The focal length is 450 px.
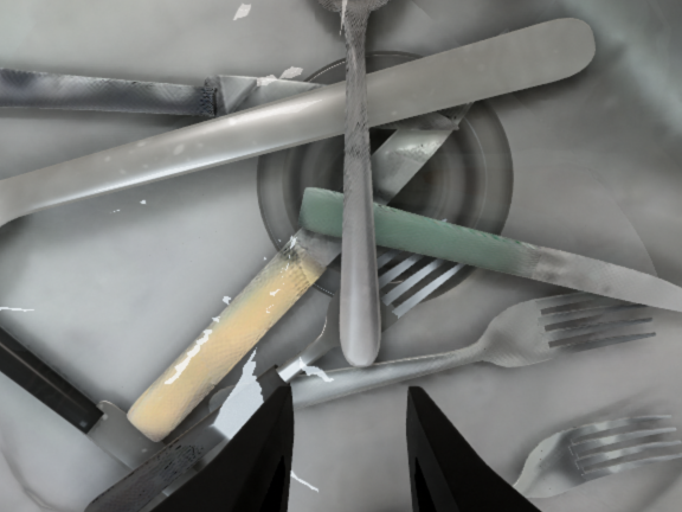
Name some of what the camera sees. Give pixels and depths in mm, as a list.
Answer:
- pointed utensil [628, 280]: 157 mm

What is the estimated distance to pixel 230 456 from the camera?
0.074 metres

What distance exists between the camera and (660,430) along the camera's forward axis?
17.2 centimetres

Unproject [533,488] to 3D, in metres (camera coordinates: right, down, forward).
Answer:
(0.075, 0.090, 0.181)

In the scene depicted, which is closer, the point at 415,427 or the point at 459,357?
the point at 415,427

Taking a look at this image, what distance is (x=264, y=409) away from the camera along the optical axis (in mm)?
92

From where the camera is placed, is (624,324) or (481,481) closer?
(481,481)

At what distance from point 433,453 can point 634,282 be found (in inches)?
4.76

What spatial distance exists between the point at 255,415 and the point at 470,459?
0.041 meters

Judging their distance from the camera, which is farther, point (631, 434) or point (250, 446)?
point (631, 434)

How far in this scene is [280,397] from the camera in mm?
97

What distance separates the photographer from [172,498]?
6.3cm

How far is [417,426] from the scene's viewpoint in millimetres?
90

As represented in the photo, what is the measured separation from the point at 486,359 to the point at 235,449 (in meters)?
0.118

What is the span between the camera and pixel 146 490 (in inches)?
6.86

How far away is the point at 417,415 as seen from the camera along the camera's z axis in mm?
90

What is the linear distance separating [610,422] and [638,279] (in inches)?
2.32

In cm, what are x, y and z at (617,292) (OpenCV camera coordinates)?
(9.7, 1.2, 15.8)
